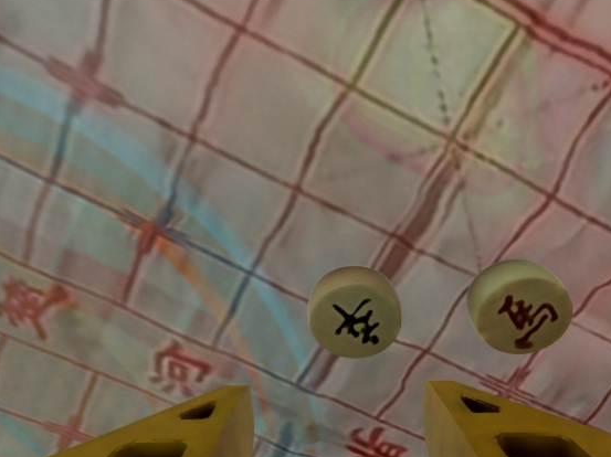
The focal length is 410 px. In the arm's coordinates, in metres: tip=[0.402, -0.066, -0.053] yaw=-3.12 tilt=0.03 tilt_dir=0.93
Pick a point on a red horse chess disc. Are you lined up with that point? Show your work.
Red horse chess disc: pixel (529, 298)
Where the gripper would land: (335, 317)
Error right in the image ≈ 0.051 m
Error up in the image ≈ 0.005 m
Image right, in the arm's axes = (cos(yaw), sin(yaw)) = (cos(-3.12), sin(-3.12)) = (-1.000, -0.022)
Image up, in the arm's axes = (-sin(yaw), cos(yaw)) = (0.022, -1.000)
Move = error right * image right + error up * image up = 0.051 * (-1.000, -0.022) + 0.005 * (0.022, -1.000) = (-0.051, -0.006) m
Goal = tip + move = (0.402, -0.066) + (-0.051, -0.006) = (0.351, -0.072) m
Distance to move = sqrt((-0.051)^2 + (-0.006)^2) = 0.051 m
Lined up (within 0.02 m)? 0.051 >= 0.02, so no
